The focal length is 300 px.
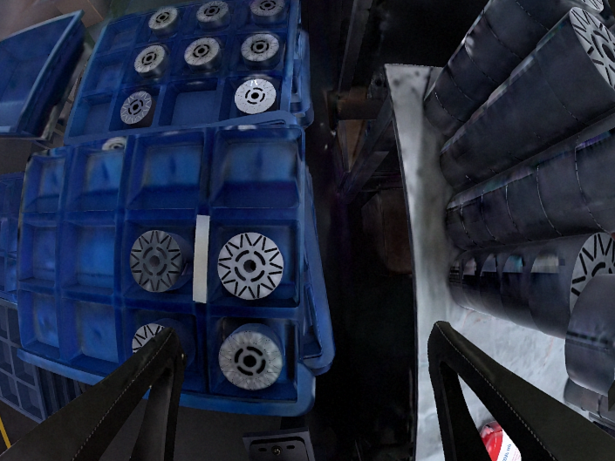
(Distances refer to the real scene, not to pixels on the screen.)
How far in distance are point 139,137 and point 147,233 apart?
0.137 meters

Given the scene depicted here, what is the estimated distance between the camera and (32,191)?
0.363m

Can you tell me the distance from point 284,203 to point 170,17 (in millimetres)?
553

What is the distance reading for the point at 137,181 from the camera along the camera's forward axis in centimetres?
36.2

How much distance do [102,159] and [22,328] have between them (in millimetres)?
325

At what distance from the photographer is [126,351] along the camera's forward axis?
0.324 meters

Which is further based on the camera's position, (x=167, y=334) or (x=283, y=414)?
(x=283, y=414)

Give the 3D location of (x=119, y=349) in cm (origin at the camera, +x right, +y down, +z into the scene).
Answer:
(-25.0, 15.8, 32.2)

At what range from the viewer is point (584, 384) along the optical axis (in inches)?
4.18

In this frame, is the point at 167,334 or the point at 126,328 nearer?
the point at 167,334

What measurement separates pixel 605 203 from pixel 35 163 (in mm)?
706

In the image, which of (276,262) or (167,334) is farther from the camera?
(276,262)

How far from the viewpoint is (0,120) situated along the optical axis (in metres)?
0.612

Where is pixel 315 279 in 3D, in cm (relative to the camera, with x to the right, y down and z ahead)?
(1.0, 6.3, 38.6)

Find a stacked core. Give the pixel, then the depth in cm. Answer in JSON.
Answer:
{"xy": [471, 223], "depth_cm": 27.4}

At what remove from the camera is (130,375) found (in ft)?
0.212

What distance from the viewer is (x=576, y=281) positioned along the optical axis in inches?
4.91

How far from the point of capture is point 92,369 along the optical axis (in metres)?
0.318

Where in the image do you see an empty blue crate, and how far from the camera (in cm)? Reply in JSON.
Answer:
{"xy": [30, 73], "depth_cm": 62.8}
